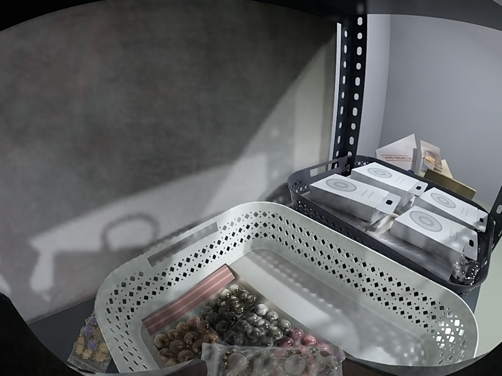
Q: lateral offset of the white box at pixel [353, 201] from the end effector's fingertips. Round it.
12 centimeters right

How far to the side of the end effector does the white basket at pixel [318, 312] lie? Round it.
6 centimeters right

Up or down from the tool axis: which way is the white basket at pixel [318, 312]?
Down

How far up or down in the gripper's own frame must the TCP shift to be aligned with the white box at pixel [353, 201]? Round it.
3 centimeters up

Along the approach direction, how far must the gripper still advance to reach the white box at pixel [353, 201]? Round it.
23 centimeters

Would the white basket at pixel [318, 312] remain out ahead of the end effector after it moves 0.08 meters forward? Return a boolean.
True

